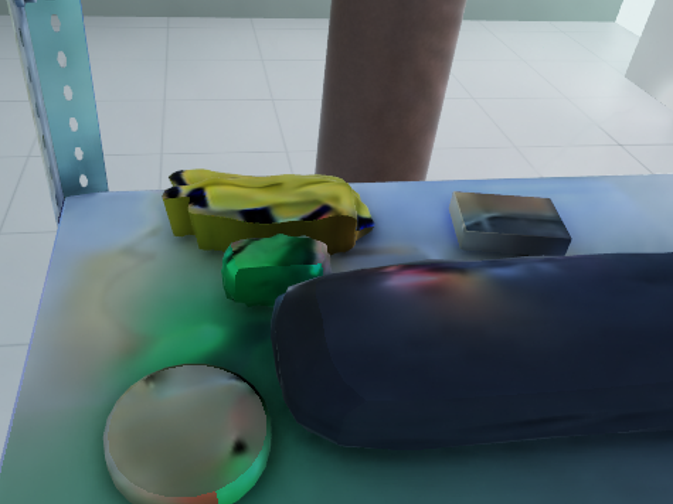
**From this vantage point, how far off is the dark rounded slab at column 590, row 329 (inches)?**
~13.9 in

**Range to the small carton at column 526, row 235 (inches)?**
~18.5 in

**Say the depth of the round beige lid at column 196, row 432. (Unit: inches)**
~12.1 in

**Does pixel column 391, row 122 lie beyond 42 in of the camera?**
no

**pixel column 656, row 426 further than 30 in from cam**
no

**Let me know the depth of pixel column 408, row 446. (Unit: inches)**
~12.5 in

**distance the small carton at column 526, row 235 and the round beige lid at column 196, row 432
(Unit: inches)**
~11.4 in

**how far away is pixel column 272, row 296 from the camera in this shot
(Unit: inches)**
~15.5 in

